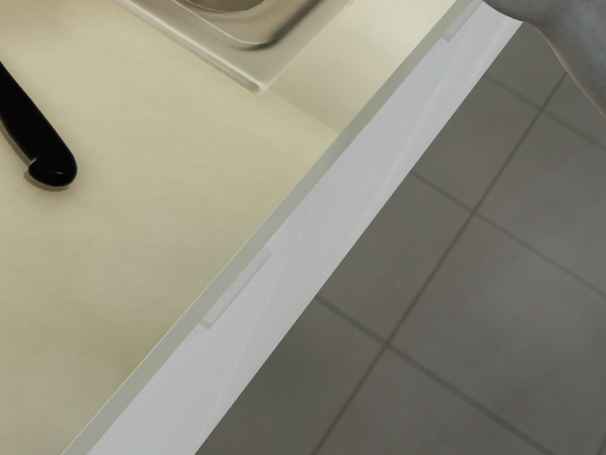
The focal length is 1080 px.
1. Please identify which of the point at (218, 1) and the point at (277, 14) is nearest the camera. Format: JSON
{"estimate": "point at (277, 14)"}
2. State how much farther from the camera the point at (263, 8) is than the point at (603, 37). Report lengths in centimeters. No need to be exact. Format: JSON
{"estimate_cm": 31}
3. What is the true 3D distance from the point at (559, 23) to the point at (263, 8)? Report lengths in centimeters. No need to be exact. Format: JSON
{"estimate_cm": 36}
